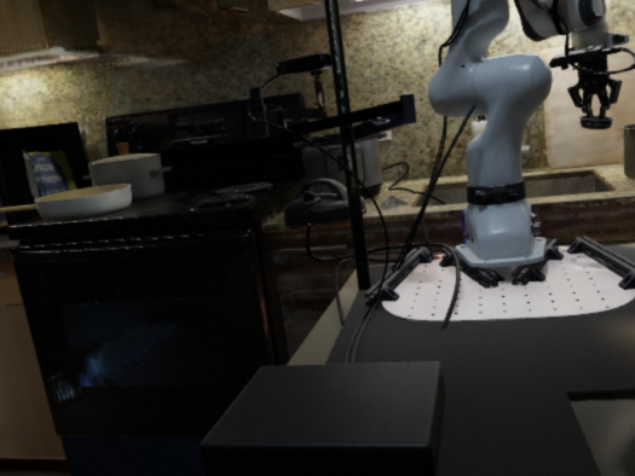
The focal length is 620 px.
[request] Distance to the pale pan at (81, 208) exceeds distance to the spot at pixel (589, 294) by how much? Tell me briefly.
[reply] 0.73 metres more distance.
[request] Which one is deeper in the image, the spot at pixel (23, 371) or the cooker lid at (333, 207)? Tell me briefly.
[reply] The spot at pixel (23, 371), it's more distant.
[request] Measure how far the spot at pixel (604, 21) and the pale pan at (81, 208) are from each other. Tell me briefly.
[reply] They're about 1.48 metres apart.
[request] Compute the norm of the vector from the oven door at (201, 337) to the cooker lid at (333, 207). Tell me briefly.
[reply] That's roughly 0.53 metres.
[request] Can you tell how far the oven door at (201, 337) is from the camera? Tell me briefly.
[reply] Around 1.74 metres.
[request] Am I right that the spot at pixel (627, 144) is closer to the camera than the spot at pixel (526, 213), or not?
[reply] No
